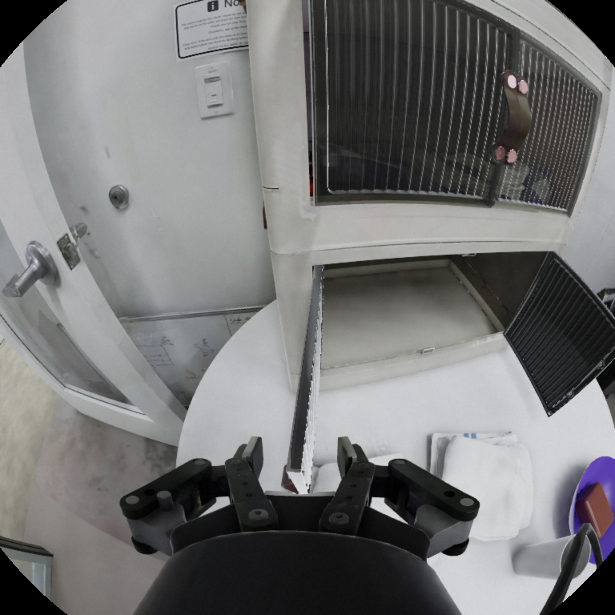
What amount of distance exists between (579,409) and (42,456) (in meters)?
2.246

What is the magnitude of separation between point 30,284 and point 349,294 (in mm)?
635

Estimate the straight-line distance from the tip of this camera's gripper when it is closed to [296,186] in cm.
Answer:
19.4

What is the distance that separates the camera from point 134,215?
0.552 meters

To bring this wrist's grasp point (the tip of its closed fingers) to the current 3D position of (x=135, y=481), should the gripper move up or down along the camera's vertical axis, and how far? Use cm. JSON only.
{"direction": "down", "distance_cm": 69.2}

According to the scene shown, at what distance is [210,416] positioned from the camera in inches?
15.73

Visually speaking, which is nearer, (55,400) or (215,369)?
(215,369)

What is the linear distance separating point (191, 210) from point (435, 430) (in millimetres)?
668

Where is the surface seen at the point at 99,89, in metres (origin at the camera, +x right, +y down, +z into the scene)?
(-0.451, -0.473, 0.316)

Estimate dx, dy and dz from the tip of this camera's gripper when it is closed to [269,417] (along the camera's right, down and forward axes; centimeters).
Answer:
(-5.6, 8.0, 23.4)

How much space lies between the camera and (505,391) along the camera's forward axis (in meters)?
0.396

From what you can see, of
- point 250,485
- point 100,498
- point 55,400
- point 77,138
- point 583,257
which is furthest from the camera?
point 55,400

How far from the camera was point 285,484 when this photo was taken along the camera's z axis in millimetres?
189

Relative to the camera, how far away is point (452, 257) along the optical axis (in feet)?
2.084

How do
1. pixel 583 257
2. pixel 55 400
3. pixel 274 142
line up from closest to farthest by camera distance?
1. pixel 274 142
2. pixel 583 257
3. pixel 55 400

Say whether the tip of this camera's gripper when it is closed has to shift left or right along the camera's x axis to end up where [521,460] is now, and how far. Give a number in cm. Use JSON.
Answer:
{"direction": "right", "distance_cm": 32.8}

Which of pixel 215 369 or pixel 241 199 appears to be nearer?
pixel 215 369

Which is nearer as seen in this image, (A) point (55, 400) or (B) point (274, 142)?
(B) point (274, 142)

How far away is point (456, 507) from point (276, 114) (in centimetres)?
24.1

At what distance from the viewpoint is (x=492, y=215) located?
0.782 ft

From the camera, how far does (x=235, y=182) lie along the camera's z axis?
0.530 meters

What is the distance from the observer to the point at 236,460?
119mm

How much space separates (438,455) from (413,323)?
27.5cm

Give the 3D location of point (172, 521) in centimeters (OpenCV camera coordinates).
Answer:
(-4.8, 7.6, 6.6)

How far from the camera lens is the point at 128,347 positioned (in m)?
0.482

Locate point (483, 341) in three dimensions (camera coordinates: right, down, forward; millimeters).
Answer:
(331, 64, 429)

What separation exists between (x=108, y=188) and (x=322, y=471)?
739mm
